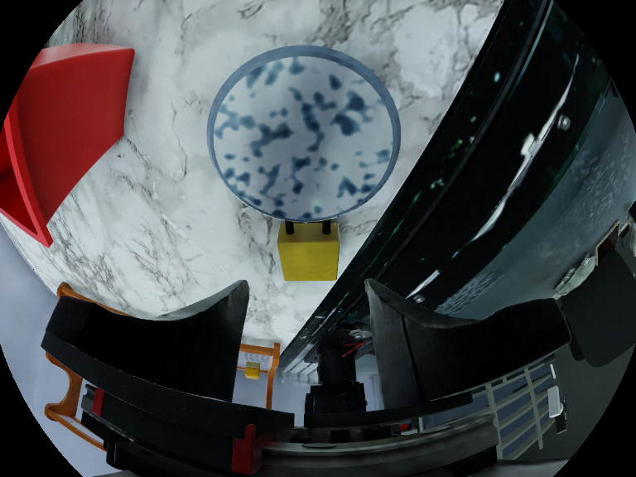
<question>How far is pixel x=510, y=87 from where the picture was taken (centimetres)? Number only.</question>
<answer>9.5</answer>
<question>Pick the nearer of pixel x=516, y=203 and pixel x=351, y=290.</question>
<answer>pixel x=516, y=203</answer>
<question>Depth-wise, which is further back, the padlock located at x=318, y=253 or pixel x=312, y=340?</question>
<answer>pixel x=312, y=340</answer>
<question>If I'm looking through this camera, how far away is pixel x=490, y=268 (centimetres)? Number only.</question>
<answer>22.5</answer>
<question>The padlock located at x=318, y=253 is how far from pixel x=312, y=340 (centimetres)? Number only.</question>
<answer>25.5</answer>
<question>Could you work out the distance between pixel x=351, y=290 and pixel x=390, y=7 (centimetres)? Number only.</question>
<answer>24.6</answer>
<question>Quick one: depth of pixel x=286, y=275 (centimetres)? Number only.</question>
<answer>18.2</answer>
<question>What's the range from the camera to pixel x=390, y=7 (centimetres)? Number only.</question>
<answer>7.0</answer>
